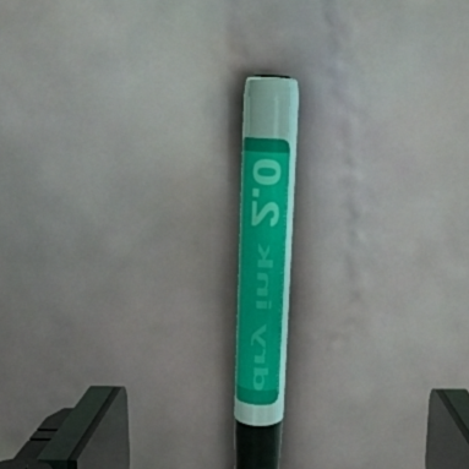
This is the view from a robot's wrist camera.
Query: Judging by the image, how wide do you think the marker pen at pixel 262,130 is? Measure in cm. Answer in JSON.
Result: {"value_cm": 1.6}
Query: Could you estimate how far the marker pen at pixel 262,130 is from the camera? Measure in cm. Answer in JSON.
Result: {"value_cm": 21.0}
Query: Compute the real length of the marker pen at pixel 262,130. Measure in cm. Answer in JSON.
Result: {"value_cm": 10.9}
